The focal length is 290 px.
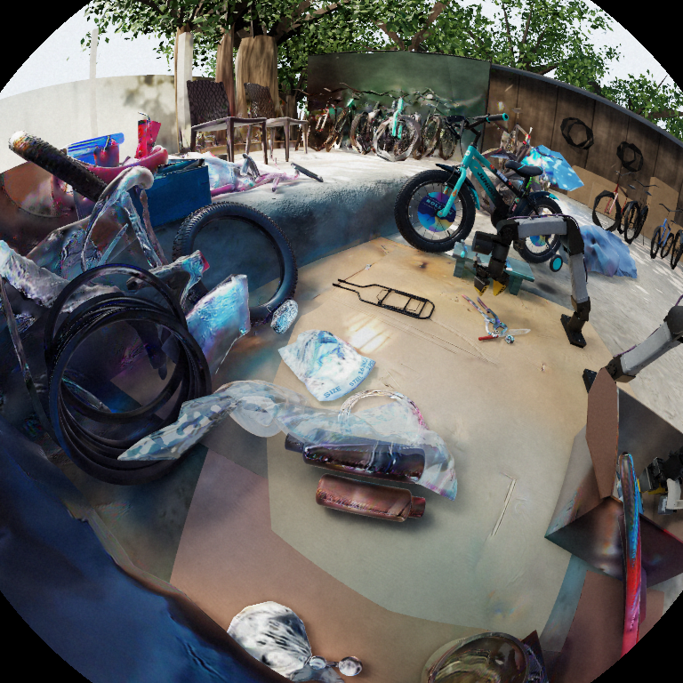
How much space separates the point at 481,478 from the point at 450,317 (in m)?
0.580

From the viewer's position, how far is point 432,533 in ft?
1.355

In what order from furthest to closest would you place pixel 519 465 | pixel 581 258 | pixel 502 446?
pixel 581 258 > pixel 502 446 > pixel 519 465

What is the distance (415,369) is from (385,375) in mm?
87

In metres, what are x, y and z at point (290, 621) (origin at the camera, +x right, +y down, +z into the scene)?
(-0.073, 0.398, 0.274)

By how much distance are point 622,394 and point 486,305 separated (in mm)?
655

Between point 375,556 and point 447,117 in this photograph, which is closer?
point 375,556

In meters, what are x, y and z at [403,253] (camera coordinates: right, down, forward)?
(0.303, -0.429, 1.362)

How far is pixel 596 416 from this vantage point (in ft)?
1.221

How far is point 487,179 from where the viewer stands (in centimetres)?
119.6

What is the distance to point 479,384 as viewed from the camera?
2.290 ft

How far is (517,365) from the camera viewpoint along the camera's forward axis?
0.762 metres

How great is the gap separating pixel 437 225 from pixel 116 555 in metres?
1.652

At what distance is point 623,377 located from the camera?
52.4 centimetres

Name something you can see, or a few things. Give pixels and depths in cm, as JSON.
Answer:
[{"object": "loose black tyre", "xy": [288, 265], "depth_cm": 92.4}, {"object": "clear plastic bag", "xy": [343, 437], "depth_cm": 45.3}]

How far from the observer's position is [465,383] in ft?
2.296

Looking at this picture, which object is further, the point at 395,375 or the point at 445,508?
the point at 395,375

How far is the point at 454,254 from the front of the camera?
44.42 inches
